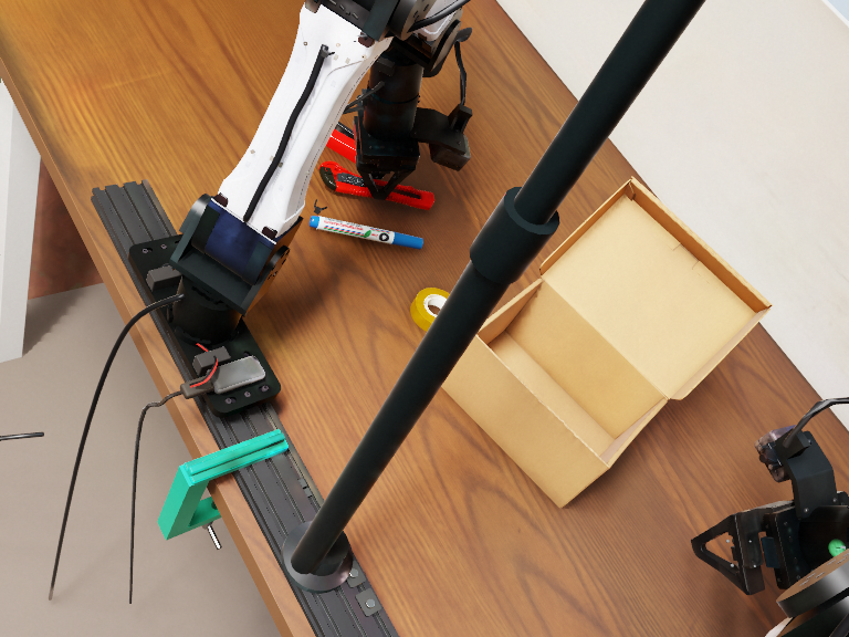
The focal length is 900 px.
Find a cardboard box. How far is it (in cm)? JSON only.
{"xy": [555, 376], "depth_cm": 105.2}
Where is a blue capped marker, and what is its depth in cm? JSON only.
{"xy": [388, 239], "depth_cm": 107.0}
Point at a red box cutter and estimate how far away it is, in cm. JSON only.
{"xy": [348, 180], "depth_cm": 108.3}
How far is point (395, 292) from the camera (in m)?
1.041
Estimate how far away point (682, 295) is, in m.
0.976
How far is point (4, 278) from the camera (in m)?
1.434
